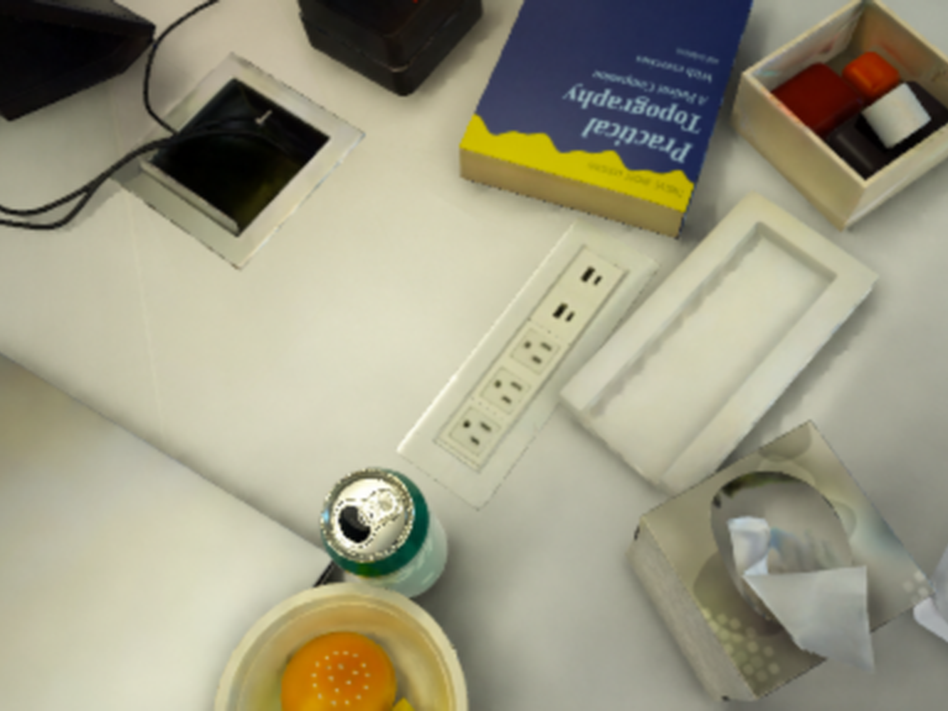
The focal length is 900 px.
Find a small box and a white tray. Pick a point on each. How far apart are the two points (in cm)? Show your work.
Small box: pixel (823, 176), depth ≈ 67.4 cm
White tray: pixel (734, 336), depth ≈ 66.0 cm
Gap in the image plane ≈ 13.9 cm
Depth gap = 67.4 - 66.0 = 1.4 cm
Distance = √(gap in the image plane² + depth gap²) = √(13.9² + 1.4²) = 14.0 cm
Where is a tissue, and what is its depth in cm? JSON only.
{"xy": [820, 625], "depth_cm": 44.3}
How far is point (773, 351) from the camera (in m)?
0.635
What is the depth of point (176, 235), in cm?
74.6
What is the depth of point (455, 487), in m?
0.645
